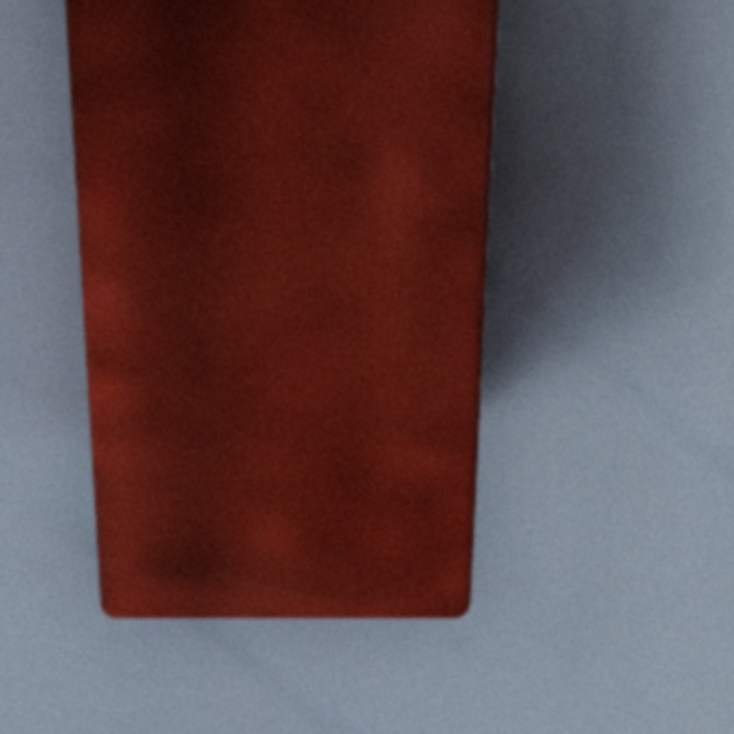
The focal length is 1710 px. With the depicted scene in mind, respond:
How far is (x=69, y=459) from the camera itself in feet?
0.519

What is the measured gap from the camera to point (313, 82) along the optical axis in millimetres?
111

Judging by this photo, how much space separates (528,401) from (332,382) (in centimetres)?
3.9

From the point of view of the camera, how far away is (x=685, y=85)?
0.142m

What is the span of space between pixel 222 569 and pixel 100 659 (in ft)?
0.148

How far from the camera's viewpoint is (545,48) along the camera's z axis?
14.0 centimetres

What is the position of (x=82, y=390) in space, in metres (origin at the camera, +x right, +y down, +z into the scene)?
(-0.026, 0.002, 0.155)

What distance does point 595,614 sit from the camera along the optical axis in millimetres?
167

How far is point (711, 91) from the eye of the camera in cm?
14.2

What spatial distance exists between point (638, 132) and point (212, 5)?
0.049 m

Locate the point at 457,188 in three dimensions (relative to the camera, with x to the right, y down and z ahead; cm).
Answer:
(0.6, -1.2, 11.5)

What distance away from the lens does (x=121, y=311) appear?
0.389ft

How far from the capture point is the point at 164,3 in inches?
4.26

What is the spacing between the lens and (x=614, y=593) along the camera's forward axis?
6.54 inches

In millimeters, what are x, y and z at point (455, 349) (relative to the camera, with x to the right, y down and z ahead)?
(6, -1, 120)
